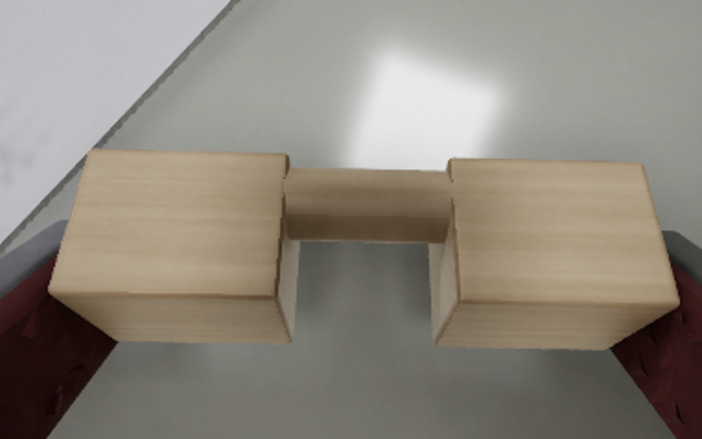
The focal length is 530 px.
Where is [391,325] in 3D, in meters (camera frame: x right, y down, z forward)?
(0.009, 0.022, 0.109)

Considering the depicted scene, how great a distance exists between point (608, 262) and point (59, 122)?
0.342 ft

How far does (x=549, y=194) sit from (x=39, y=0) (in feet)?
0.342

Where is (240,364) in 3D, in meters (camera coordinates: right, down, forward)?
(-0.023, 0.031, 0.112)

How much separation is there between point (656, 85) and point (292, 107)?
0.071 m

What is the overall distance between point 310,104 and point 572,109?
0.051 m

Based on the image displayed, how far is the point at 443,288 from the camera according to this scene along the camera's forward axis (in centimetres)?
6.7

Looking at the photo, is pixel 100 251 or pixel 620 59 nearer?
pixel 100 251

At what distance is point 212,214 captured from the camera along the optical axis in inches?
2.44

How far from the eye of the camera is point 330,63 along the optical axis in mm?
106

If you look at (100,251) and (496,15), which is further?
(496,15)

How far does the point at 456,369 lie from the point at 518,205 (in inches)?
2.21

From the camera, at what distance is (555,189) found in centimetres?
6.4

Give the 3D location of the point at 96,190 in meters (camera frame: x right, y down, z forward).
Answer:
(-0.030, -0.003, 0.064)

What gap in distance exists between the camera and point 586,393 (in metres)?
0.106

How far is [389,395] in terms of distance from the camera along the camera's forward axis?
110 mm

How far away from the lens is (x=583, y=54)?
0.335 ft

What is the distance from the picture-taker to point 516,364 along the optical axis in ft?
0.351

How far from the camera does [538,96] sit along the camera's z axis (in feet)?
0.339
